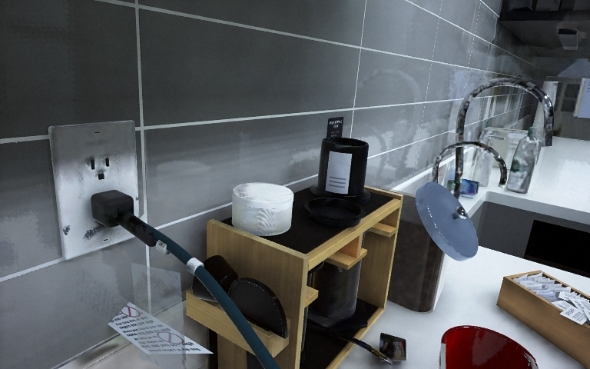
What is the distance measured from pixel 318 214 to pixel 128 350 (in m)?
0.236

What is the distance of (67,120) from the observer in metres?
0.301

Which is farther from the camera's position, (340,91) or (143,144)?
(340,91)

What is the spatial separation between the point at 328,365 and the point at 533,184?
4.403 feet

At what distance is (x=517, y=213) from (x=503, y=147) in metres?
0.469

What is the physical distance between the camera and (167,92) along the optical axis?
0.369 m

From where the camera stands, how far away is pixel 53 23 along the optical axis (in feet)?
0.914

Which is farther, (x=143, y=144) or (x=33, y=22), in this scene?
(x=143, y=144)

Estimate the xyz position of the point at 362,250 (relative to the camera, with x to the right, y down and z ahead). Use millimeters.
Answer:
(87, 84, 493)

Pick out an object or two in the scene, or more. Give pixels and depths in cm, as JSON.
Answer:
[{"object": "dish soap bottle", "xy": [515, 182], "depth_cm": 133.0}, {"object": "power cord", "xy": [103, 207], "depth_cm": 30.7}, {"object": "black canister", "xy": [332, 181], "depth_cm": 51.6}, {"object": "lid", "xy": [451, 215], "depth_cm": 61.9}, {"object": "small white container", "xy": [263, 203], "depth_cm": 38.8}]

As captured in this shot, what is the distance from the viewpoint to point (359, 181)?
1.708 feet

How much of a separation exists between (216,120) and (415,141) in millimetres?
715

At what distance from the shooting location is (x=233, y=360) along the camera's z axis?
1.445 ft

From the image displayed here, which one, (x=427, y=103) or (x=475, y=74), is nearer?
(x=427, y=103)

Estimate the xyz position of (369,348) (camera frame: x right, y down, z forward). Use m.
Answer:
(0.095, 0.210, 0.494)

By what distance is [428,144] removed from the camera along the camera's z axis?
44.18 inches

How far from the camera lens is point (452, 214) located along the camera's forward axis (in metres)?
0.618

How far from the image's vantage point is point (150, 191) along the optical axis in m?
0.378
